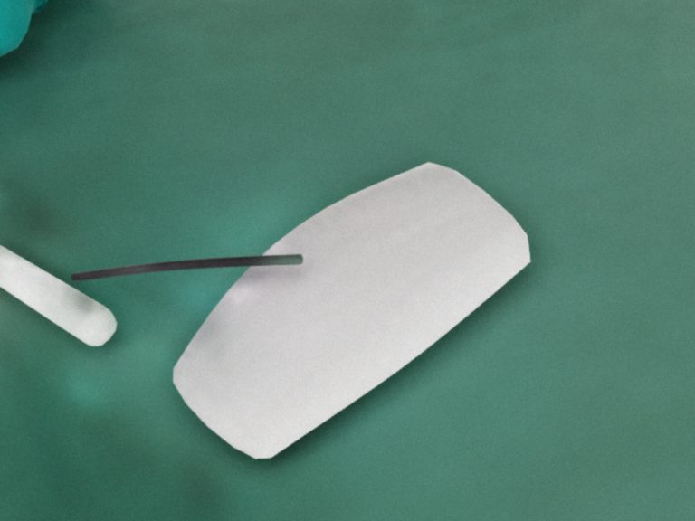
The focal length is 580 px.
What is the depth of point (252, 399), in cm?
20.0
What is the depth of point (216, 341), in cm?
21.3
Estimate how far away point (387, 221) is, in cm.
24.1
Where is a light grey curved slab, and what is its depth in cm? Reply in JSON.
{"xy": [349, 330], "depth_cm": 21.1}
